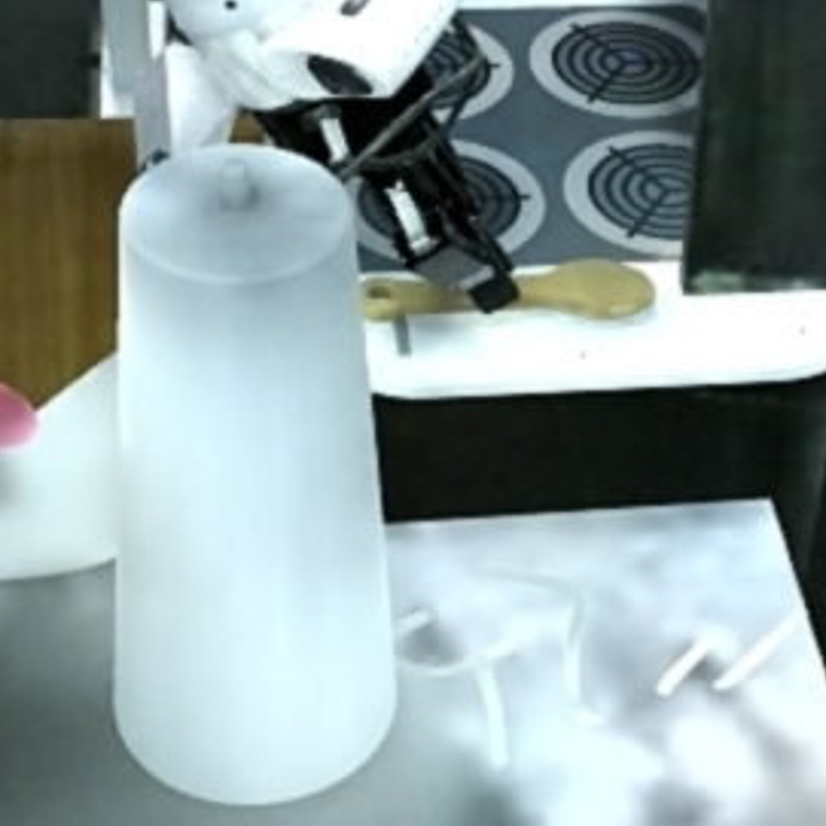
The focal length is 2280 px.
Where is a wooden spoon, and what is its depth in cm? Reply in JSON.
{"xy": [562, 284], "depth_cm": 118.3}
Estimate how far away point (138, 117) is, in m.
1.101
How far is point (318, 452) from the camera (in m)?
0.614
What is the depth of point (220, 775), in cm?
67.6
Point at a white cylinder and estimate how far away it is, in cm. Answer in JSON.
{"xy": [233, 696], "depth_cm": 65.6}
